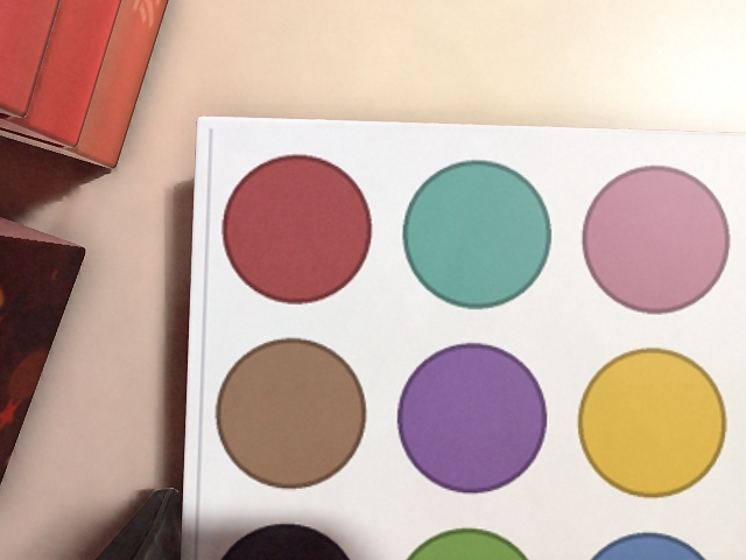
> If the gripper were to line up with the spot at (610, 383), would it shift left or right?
right
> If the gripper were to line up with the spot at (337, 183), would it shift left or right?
left
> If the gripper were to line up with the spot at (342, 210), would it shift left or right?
left
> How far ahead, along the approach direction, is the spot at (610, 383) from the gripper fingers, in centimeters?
around 1.0 cm
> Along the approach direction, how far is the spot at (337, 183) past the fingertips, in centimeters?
around 3.0 cm
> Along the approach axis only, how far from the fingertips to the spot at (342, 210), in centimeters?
around 2.7 cm
